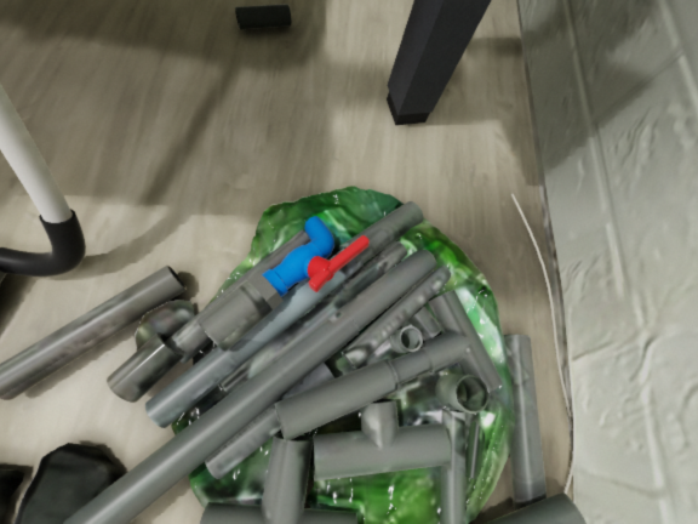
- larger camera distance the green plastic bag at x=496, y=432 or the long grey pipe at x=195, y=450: green plastic bag
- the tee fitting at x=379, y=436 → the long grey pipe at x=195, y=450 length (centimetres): 12.5
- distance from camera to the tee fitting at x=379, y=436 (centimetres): 23.5
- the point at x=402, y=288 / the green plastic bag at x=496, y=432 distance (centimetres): 13.4
